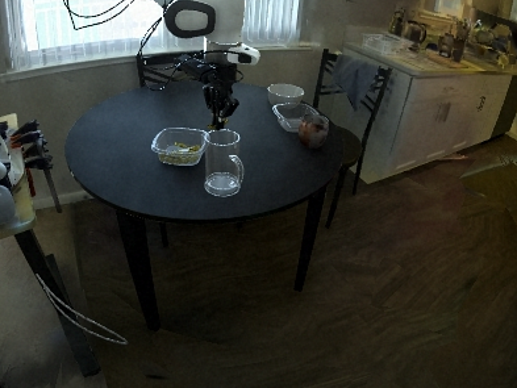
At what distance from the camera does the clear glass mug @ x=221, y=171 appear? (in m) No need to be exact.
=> roughly 0.9 m
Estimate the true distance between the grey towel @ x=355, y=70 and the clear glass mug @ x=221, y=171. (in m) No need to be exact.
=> roughly 1.4 m
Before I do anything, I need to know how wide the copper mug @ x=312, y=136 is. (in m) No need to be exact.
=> roughly 0.1 m
